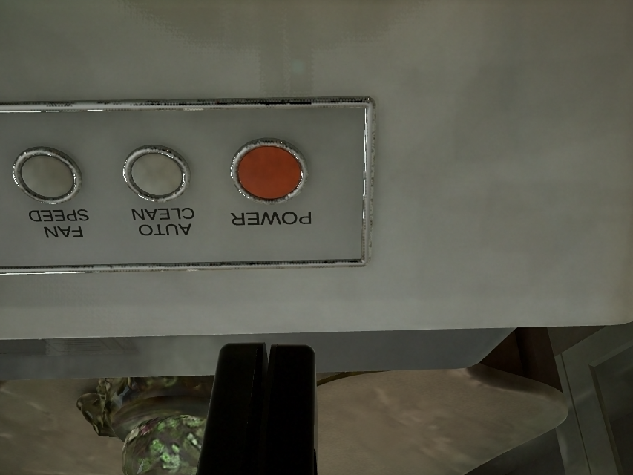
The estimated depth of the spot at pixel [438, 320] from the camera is 216 mm.
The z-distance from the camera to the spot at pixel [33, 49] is 166 mm.
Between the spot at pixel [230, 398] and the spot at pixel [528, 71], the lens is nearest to the spot at pixel [230, 398].
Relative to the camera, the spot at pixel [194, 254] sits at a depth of 201 mm.
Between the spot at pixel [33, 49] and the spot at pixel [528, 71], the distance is 106 mm.
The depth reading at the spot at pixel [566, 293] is 211 mm.
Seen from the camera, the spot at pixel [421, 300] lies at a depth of 212 mm.
